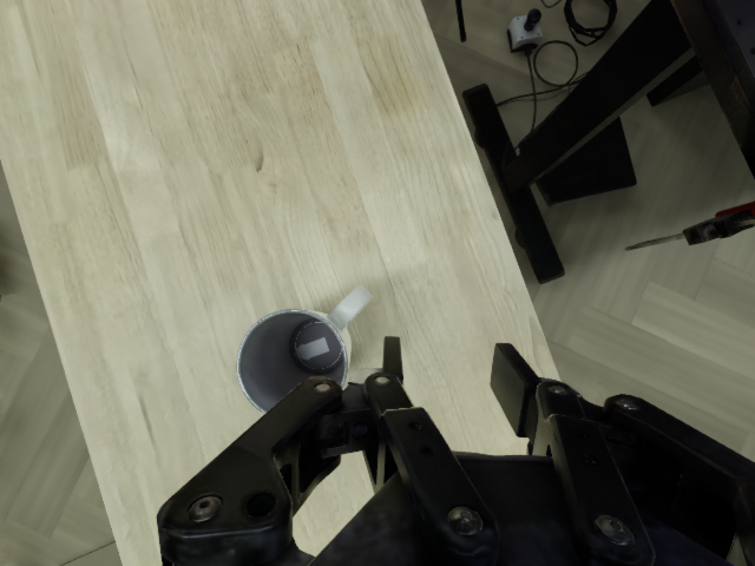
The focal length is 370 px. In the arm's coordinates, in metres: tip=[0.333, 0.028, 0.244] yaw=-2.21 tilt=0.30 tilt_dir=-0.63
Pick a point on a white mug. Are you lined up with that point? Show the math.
White mug: at (270, 350)
Spot straight below the gripper: (408, 324)
Error right in the image ≈ -0.130 m
Error up in the image ≈ -0.026 m
Image right, in the arm's axes = (cos(yaw), sin(yaw)) = (cos(-2.21), sin(-2.21)) = (-0.597, -0.803)
Image up, in the arm's axes = (-sin(yaw), cos(yaw)) = (0.803, -0.597)
Move = error right · image right + error up · image up = -0.130 · (-0.597, -0.803) + (-0.026) · (0.803, -0.597) = (0.057, 0.120) m
New position = tip + move = (0.333, 0.028) + (0.057, 0.120) = (0.390, 0.148) m
Distance to move = √(0.057² + 0.120²) = 0.133 m
Lined up (within 0.02 m)? 0.133 ≥ 0.02, so no
